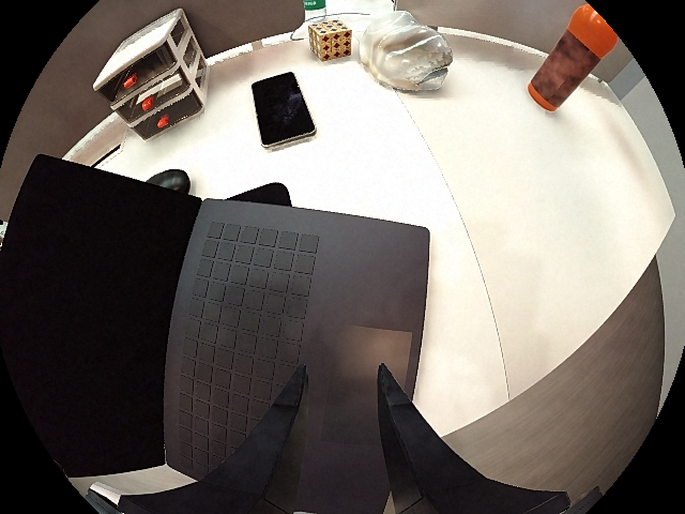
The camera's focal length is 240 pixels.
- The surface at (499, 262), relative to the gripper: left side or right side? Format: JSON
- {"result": "right"}
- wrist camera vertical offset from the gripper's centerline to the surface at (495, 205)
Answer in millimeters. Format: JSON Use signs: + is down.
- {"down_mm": -30}
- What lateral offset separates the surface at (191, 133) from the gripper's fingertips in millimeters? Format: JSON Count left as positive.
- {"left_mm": 240}
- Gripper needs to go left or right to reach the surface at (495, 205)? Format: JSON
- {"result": "right"}
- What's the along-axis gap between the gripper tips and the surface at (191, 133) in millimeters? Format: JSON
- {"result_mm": 290}
